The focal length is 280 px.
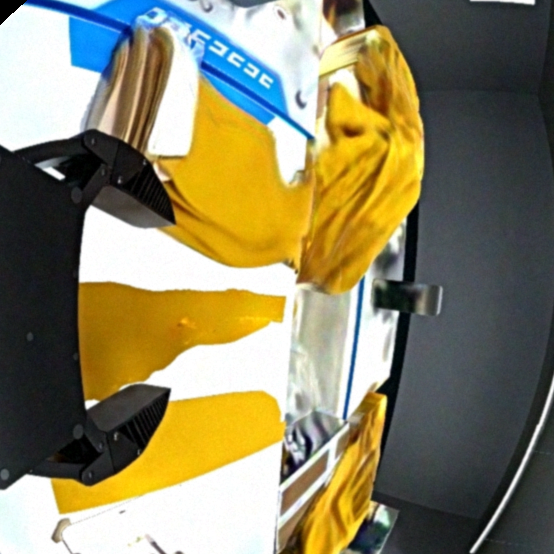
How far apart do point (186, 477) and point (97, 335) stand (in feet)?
0.730

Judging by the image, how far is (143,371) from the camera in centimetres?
25.0

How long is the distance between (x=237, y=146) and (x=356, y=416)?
87.2cm

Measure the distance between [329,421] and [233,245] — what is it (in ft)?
2.189

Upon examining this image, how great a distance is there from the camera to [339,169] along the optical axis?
0.509 meters

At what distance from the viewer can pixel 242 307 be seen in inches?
14.24

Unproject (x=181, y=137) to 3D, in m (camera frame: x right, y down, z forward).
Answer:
(-0.084, -0.124, 0.220)

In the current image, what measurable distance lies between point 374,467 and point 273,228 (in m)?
1.095

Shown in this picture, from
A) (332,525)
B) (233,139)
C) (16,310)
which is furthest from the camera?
(332,525)

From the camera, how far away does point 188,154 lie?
0.247 metres

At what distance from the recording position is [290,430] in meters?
0.713

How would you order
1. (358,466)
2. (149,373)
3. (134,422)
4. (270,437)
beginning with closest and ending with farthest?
(134,422)
(149,373)
(270,437)
(358,466)

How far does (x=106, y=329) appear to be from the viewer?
22.0 cm

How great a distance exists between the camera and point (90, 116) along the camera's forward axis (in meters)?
0.177

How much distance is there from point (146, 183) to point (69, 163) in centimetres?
4.4

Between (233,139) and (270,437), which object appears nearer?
(233,139)

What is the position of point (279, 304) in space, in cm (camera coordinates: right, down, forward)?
(0.4, 4.2, 42.6)

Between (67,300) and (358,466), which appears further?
(358,466)

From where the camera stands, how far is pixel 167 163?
0.223 meters

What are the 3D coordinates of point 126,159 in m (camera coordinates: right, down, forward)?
(-0.066, -0.054, 0.106)

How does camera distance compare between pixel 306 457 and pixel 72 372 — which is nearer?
pixel 72 372

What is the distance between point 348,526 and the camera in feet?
2.266

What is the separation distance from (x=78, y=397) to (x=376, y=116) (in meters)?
0.755
